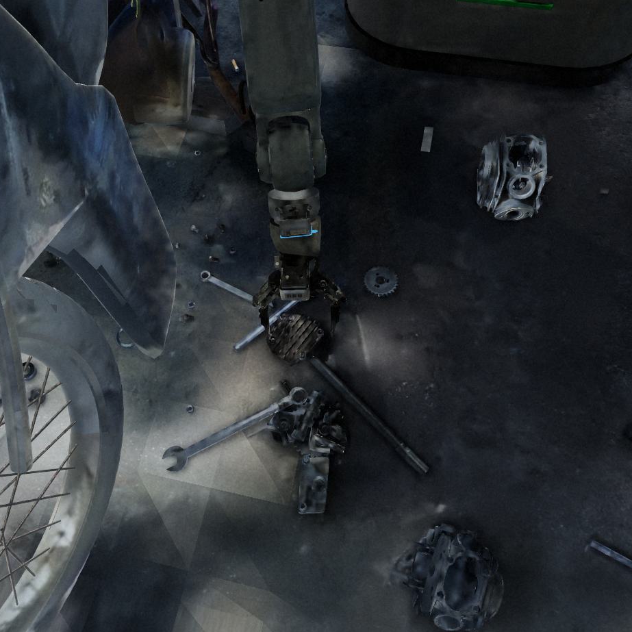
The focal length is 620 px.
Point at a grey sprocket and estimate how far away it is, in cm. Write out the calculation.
Pixel: (368, 280)
Opposite edges: (362, 277), (398, 284)
Apparent size = sqrt((398 - 362)^2 + (284 - 277)^2) = 37 px
True size: about 6.3 cm
Distance = focal length * true size / apparent size = 620 * 6.3 / 37 = 105.6 cm
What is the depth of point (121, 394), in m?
0.78
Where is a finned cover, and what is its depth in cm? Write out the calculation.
Pixel: (298, 337)
Opposite edges: (279, 360), (306, 318)
Apparent size = sqrt((306 - 279)^2 + (360 - 318)^2) = 50 px
True size: about 8.6 cm
Distance = focal length * true size / apparent size = 620 * 8.6 / 50 = 106.6 cm
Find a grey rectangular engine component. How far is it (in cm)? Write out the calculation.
Pixel: (317, 470)
Opposite edges: (311, 513), (315, 457)
Apparent size = sqrt((315 - 311)^2 + (513 - 457)^2) = 56 px
True size: about 8.2 cm
Distance = focal length * true size / apparent size = 620 * 8.2 / 56 = 90.8 cm
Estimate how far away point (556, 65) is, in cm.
114.9
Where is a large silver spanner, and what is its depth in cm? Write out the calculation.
Pixel: (253, 418)
Opposite edges: (176, 458), (303, 388)
Apparent size = sqrt((303 - 176)^2 + (458 - 388)^2) = 145 px
True size: about 22.4 cm
Distance = focal length * true size / apparent size = 620 * 22.4 / 145 = 95.8 cm
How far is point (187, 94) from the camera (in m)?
0.87
